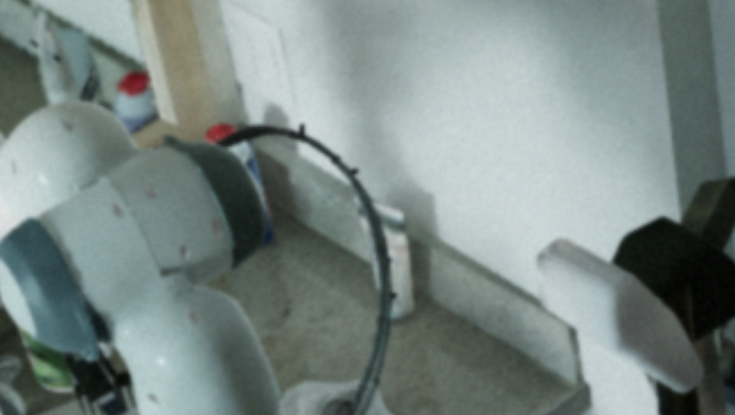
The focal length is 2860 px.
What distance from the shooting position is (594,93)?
8.637 feet

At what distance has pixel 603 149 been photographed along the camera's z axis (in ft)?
8.753

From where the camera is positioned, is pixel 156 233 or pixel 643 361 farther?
pixel 156 233

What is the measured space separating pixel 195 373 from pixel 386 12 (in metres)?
0.781

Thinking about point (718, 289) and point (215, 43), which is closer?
point (718, 289)

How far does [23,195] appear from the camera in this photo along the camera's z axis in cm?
229.8

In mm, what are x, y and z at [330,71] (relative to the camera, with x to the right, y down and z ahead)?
(-39, -144, 3023)

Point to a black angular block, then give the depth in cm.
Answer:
[632,278], 201.3 cm

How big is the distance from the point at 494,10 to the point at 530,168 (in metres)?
0.177

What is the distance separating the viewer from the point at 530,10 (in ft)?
8.690

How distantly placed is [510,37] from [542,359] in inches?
15.72

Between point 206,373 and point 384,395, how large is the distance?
2.590 ft

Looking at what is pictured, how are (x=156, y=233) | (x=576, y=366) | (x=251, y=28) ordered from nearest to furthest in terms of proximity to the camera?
(x=156, y=233), (x=576, y=366), (x=251, y=28)

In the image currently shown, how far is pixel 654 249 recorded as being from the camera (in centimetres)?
208.6

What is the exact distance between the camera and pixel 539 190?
279.7 centimetres

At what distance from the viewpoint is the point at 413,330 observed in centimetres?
302.2

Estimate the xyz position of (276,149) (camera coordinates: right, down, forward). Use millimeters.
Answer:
(-102, -64, 3193)

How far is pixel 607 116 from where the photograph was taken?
263.3cm
